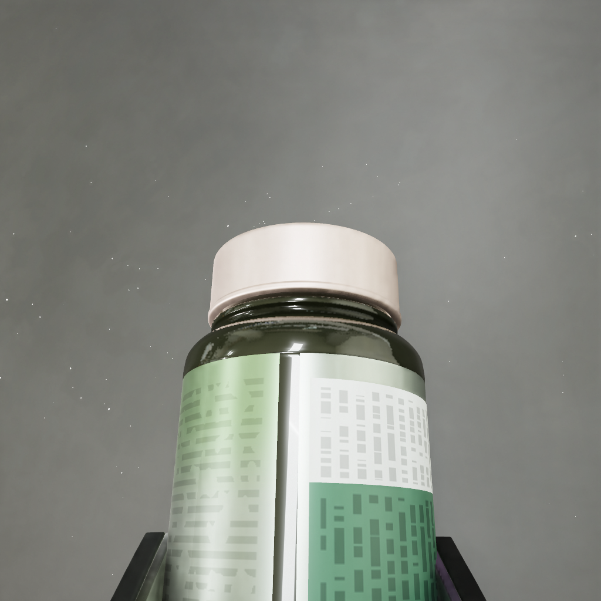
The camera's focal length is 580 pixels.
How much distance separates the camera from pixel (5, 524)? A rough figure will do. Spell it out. Twenty-seven centimetres
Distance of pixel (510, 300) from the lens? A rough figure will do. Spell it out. Twenty-five centimetres
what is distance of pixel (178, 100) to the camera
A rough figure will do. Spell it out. Thirty centimetres
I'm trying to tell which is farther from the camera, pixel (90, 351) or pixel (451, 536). Pixel (90, 351)
